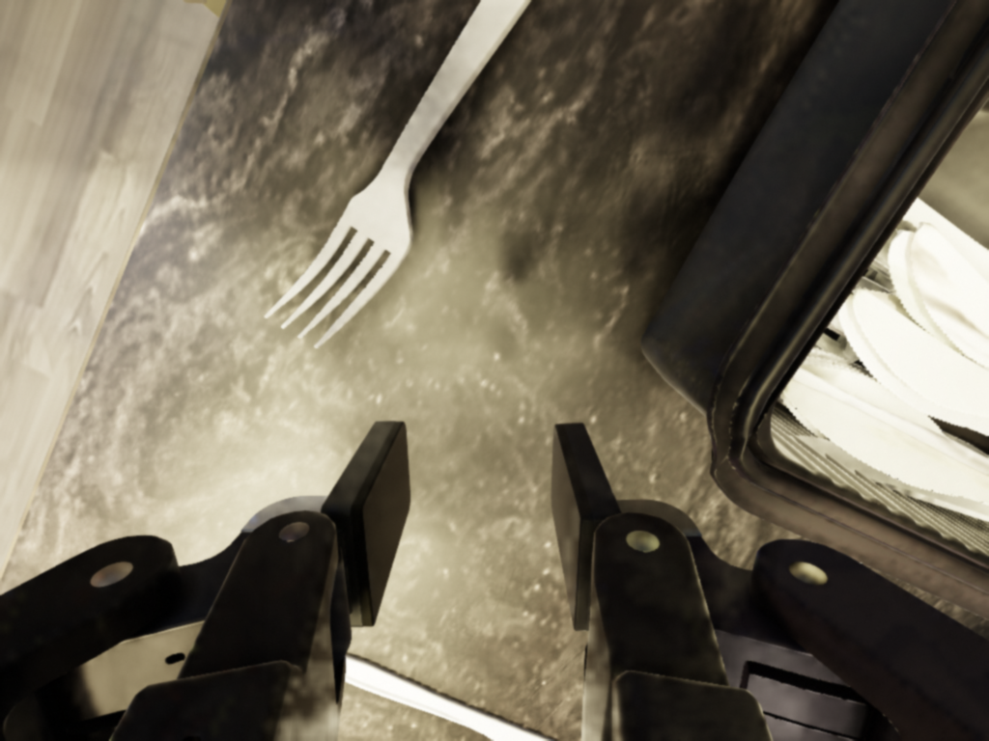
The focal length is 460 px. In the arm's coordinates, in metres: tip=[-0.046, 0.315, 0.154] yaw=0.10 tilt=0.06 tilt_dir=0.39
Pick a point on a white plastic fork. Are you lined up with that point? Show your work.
White plastic fork: at (494, 19)
Where the gripper would land: (474, 373)
Gap right in the image ≈ 0.008 m
Gap up in the image ≈ 0.110 m
Image right, in the arm's axes = (cos(yaw), sin(yaw)) = (cos(0.10), sin(0.10)) = (0.995, 0.100)
Image up, in the arm's axes = (-sin(yaw), cos(yaw)) = (-0.100, 0.995)
Move = gap right * image right + gap up * image up = 0.008 * (0.995, 0.100) + 0.110 * (-0.100, 0.995) = (-0.003, 0.110) m
New position = tip + move = (-0.046, 0.315) + (-0.003, 0.110) = (-0.049, 0.425) m
Distance to move = sqrt((-0.003)^2 + 0.110^2) = 0.110 m
Lined up (within 0.02 m)? 0.110 >= 0.02, so no
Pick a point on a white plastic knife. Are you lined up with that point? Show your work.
White plastic knife: at (397, 684)
Where the gripper would land: (474, 373)
Gap right in the image ≈ -0.038 m
Gap up in the image ≈ -0.150 m
Image right, in the arm's axes = (cos(yaw), sin(yaw)) = (cos(0.10), sin(0.10)) = (0.995, 0.100)
Image up, in the arm's axes = (-sin(yaw), cos(yaw)) = (-0.100, 0.995)
Move = gap right * image right + gap up * image up = -0.038 * (0.995, 0.100) + (-0.150) * (-0.100, 0.995) = (-0.023, -0.153) m
New position = tip + move = (-0.046, 0.315) + (-0.023, -0.153) = (-0.069, 0.162) m
Distance to move = sqrt((-0.023)^2 + (-0.153)^2) = 0.155 m
Lined up (within 0.02 m)? 0.155 >= 0.02, so no
